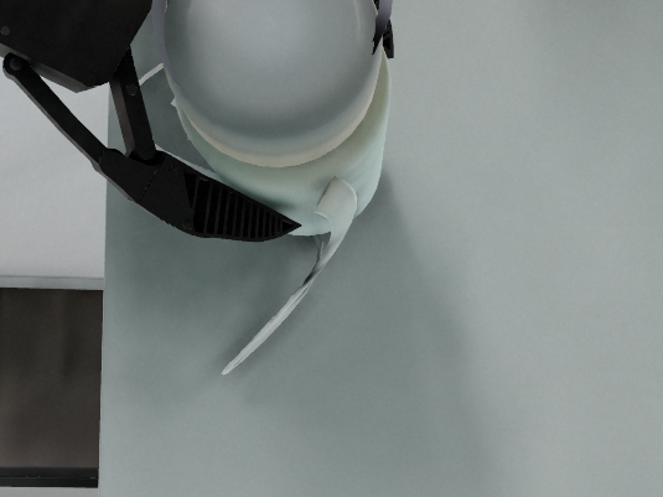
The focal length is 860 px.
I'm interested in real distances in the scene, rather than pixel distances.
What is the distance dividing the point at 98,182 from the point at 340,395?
602 mm

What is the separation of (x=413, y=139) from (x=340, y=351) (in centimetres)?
12.5

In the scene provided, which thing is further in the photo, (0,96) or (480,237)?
(0,96)

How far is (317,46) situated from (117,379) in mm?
274

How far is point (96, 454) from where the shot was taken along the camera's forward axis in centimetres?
120.3

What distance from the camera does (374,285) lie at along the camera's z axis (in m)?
0.474

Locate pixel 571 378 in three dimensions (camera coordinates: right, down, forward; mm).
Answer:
(132, 71, 471)

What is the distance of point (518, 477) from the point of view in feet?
1.526

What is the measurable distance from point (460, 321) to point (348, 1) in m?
0.253

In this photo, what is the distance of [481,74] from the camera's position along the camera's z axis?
48.7 cm

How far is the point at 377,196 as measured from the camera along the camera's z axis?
479mm

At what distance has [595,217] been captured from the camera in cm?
48.0

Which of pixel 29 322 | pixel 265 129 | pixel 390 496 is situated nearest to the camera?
pixel 265 129

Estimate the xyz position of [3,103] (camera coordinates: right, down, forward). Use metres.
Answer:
(-0.379, -0.167, 0.990)

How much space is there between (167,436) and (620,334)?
25.4 centimetres

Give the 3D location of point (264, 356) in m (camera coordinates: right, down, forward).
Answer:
(-0.037, 0.059, 0.469)

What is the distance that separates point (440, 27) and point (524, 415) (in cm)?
22.2

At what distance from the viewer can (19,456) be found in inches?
47.27

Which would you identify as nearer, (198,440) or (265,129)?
(265,129)

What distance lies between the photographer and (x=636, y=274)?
0.477m

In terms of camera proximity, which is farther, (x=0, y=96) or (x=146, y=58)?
(x=0, y=96)

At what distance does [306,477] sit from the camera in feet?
1.520

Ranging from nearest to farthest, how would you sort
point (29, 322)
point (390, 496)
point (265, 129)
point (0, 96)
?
point (265, 129) < point (390, 496) < point (0, 96) < point (29, 322)
